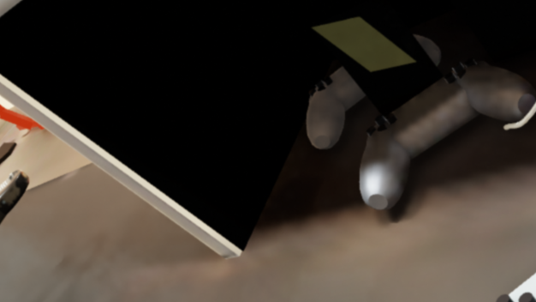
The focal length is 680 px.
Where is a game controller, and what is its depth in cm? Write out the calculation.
Position in the image: (478, 93)
Edge pixels: (359, 178), (515, 73)
Size in pixels = √((515 - 359)² + (178 - 73)²) = 188 px
Real size ≈ 14.2 cm
Depth = focal length · real size / size in pixels = 680 · 14.2 / 188 = 51.4 cm
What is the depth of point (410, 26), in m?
0.772
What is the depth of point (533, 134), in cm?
50.1
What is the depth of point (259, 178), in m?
0.690
